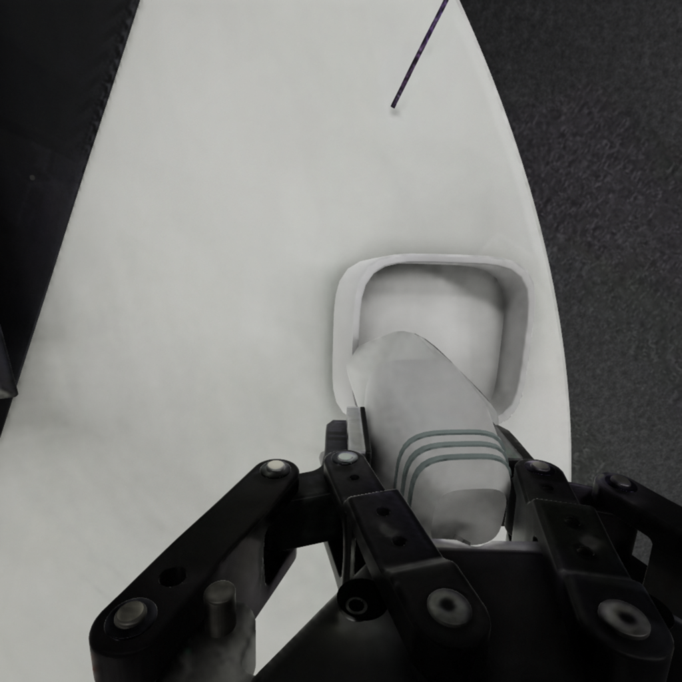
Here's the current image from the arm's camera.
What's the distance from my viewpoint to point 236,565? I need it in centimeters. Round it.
9 cm
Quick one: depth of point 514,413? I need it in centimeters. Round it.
25 cm
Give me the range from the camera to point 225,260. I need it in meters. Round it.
0.23 m
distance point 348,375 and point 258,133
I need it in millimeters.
122 mm
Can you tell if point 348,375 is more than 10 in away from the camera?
no
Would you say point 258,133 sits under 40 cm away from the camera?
yes
